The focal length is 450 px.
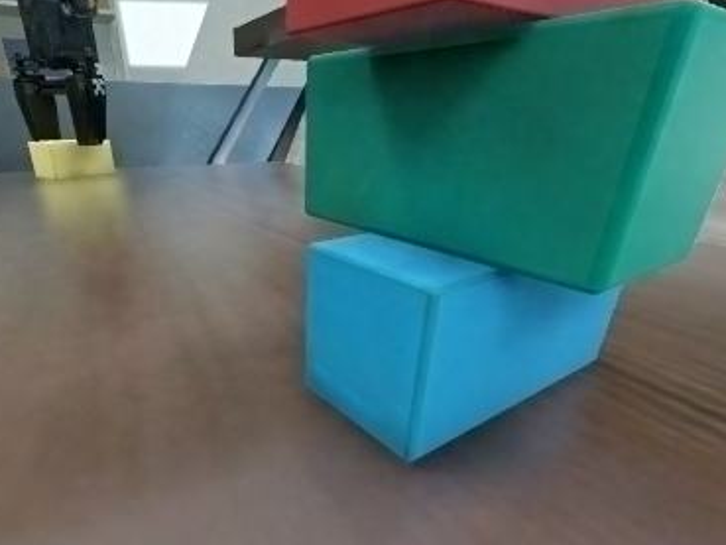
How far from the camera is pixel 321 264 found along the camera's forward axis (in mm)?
75

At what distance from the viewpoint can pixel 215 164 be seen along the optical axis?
20.42 inches

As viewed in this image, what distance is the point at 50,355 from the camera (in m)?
0.089

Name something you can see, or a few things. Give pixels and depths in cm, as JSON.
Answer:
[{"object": "blue beam", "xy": [437, 331], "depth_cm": 6.1}, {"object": "green beam", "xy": [510, 154], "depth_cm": 6.4}, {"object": "yellow beam", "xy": [52, 156], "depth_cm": 35.6}]

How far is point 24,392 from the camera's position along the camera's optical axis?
75 millimetres

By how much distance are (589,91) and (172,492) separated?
0.071 metres

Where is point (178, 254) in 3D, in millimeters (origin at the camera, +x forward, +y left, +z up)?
(170, 76, 4)

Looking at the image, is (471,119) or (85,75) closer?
(471,119)

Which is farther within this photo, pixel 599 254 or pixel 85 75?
pixel 85 75

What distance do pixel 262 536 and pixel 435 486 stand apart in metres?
0.026

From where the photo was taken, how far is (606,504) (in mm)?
63

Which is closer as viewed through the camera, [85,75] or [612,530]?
[612,530]

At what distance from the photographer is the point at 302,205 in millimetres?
283

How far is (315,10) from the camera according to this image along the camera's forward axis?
0.064 m

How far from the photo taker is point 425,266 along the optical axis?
68 millimetres

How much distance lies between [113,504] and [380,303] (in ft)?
0.155

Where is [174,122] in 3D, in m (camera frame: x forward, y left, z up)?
(0.668, 0.290, 0.202)

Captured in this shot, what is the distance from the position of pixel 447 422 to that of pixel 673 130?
4.4cm
